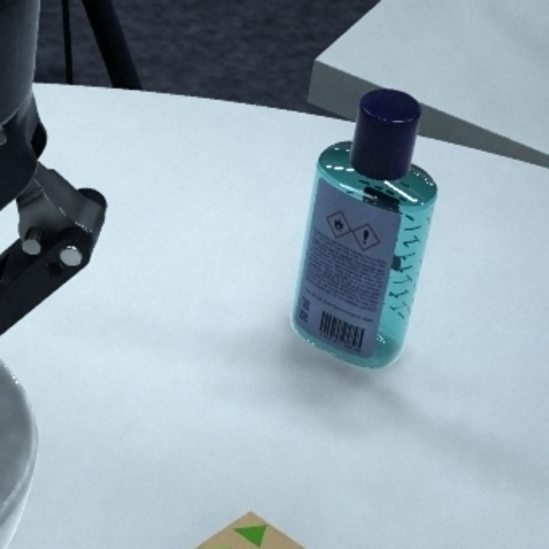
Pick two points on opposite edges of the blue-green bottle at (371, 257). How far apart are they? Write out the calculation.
Physical span ≈ 4.8 cm
Edge pixels: (303, 242), (421, 268)
Span in the image = √((421 - 303)² + (268 - 242)²) = 121 px
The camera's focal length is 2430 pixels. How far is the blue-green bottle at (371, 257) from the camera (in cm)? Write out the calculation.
Distance from the camera = focal length · physical span / span in the image = 2430 · 4.8 / 121 = 96.4 cm
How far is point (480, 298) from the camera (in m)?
1.019
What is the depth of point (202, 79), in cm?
245.8
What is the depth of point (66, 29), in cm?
162.5
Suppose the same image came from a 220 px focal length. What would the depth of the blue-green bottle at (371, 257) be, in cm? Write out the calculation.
Distance from the camera = focal length · physical span / span in the image = 220 · 4.8 / 121 = 8.7 cm
